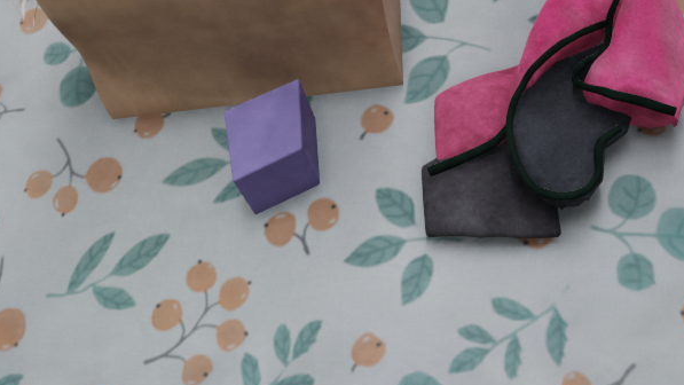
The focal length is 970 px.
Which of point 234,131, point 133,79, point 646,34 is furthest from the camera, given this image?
point 133,79

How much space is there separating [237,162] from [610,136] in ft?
0.731

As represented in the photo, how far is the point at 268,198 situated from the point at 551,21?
20.8cm

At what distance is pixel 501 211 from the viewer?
1.898 ft

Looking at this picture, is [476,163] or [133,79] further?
[133,79]

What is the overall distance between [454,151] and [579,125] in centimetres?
7.7

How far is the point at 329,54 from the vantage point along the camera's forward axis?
62.0 cm

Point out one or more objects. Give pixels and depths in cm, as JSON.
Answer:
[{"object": "purple block", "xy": [289, 155], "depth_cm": 59.2}]

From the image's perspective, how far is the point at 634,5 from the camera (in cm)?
58.0

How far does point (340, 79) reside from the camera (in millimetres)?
648

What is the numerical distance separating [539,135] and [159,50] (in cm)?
24.1

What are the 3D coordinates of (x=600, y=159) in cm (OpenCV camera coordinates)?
(14.9, -1.9, 56.0)

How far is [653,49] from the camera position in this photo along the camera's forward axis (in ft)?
1.850

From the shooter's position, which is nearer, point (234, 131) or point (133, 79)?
point (234, 131)

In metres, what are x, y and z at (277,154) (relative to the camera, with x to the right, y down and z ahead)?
(-0.039, -0.023, 0.593)

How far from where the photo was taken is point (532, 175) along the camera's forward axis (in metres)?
0.563

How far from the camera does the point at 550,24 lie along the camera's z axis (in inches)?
23.37

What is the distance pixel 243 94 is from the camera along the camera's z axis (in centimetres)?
66.4
